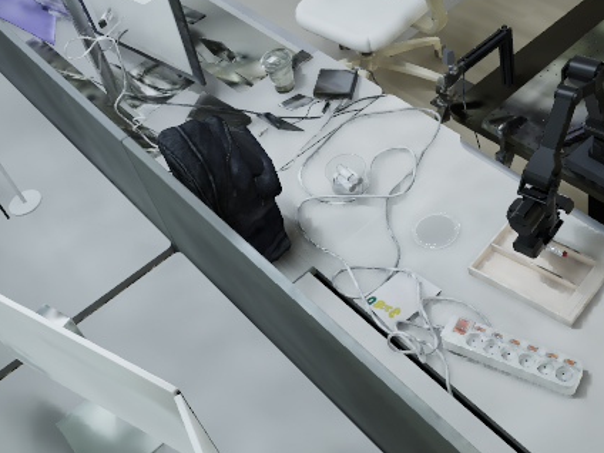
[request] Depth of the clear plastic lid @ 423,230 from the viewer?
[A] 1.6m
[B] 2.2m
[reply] [B]
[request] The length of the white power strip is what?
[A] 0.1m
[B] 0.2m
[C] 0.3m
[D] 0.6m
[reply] [C]
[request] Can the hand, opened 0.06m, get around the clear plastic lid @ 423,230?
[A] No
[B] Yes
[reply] [A]
